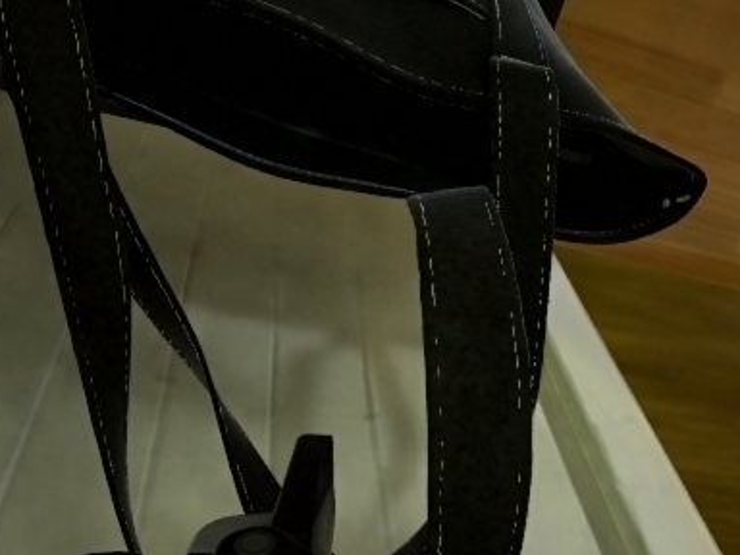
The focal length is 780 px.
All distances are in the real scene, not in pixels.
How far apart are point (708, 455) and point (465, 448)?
1.586 m

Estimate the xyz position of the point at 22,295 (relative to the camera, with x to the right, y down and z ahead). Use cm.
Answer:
(-28.3, 1.7, 65.5)

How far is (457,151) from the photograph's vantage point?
617 mm

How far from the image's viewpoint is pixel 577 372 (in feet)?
2.453

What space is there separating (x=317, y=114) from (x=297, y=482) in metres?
0.525

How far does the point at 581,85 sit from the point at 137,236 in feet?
0.806

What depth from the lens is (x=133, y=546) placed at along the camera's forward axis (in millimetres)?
291

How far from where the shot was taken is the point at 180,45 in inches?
25.40

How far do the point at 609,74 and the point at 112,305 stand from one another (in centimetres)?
102.7

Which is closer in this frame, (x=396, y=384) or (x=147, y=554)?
(x=147, y=554)

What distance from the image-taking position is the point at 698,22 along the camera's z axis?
1147 millimetres

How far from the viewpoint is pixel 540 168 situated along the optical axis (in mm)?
386

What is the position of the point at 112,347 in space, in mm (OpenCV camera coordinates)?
(-100, 28, 311)

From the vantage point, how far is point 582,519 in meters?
0.614

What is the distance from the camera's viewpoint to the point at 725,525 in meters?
1.738

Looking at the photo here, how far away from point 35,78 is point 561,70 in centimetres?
26.6

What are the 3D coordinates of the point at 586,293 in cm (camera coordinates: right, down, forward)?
(38.6, 3.1, 137.7)

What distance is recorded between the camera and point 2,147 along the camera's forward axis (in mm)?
859

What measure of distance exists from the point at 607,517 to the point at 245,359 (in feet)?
1.056
